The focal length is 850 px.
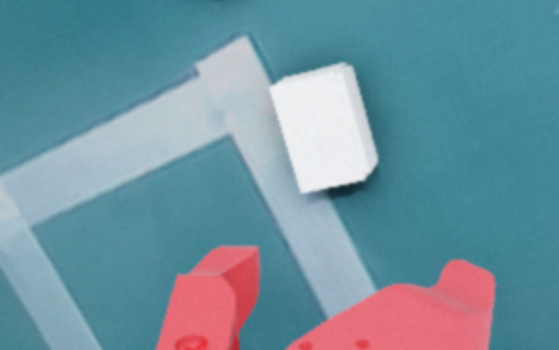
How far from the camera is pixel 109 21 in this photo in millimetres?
263

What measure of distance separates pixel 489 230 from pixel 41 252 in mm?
152

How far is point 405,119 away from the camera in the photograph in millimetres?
244

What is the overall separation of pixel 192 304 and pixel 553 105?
0.13 metres

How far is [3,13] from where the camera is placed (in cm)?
27.3

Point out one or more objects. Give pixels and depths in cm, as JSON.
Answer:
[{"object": "white block", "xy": [324, 139], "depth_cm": 23.6}]

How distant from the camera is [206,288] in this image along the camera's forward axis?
14.5cm

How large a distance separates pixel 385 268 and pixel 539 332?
5.1cm

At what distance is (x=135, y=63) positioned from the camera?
264 mm

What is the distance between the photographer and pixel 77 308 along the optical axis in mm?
297

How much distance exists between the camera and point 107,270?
11.37 inches

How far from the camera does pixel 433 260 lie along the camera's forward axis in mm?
254

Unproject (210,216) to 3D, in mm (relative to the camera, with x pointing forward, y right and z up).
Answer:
(272, -22, -13)

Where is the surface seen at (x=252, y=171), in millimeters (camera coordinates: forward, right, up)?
(263, -8, 1)
